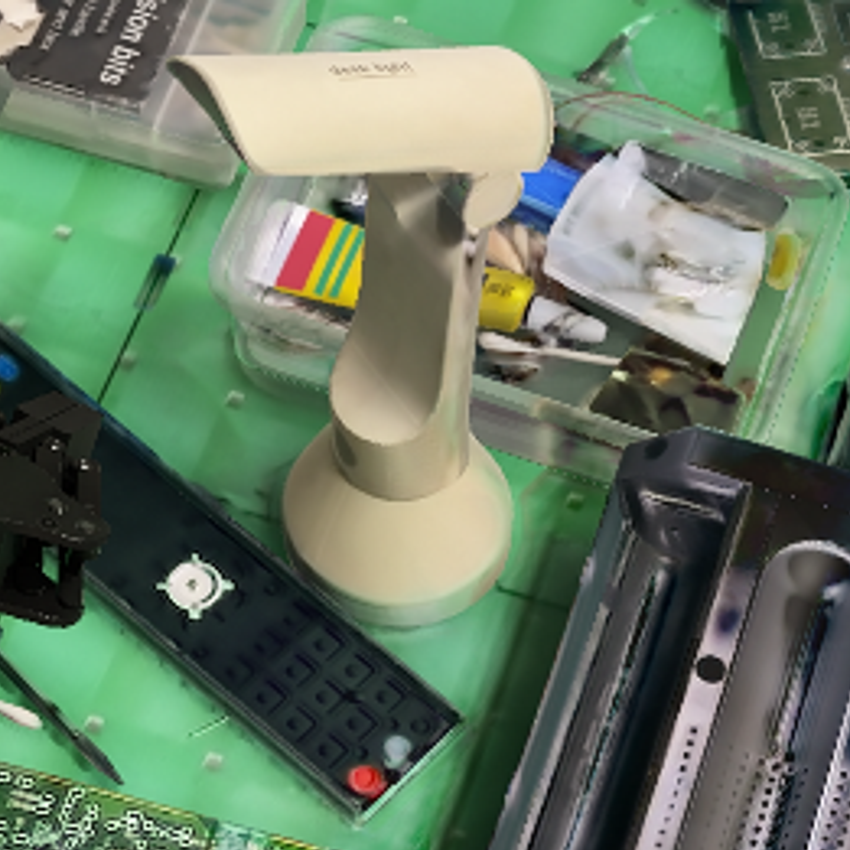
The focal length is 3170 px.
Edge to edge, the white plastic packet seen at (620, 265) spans six centimetres.
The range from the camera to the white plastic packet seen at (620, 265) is ninety-six centimetres.
